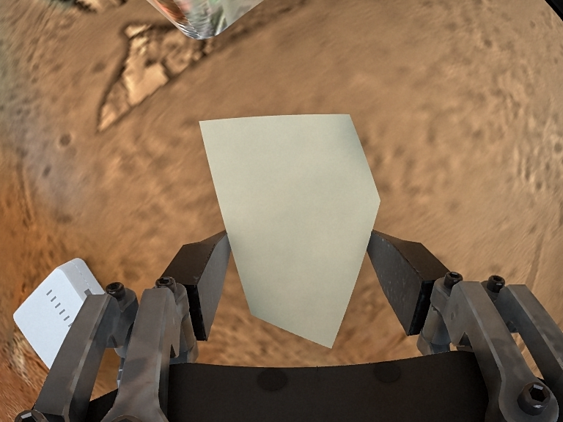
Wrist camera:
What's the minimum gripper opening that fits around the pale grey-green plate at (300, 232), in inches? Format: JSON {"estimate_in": 2.6}
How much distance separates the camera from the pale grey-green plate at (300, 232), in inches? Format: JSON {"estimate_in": 4.7}
